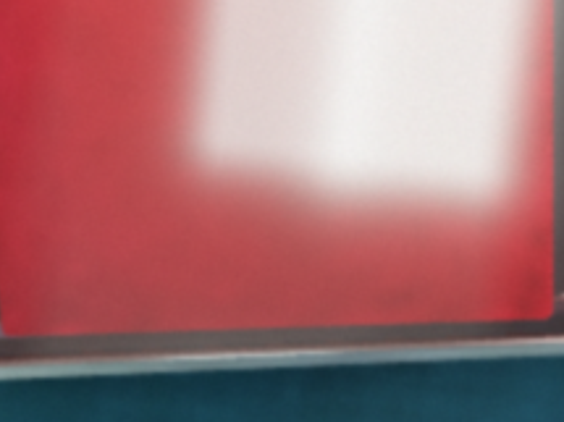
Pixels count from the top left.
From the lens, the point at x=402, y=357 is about 17.7 cm away.
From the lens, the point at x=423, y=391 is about 19.2 cm away.
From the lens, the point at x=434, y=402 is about 19.3 cm away.
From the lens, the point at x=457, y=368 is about 19.1 cm away.
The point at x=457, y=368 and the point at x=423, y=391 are 0.5 cm apart.
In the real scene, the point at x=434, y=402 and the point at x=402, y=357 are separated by 1.8 cm, point to point.
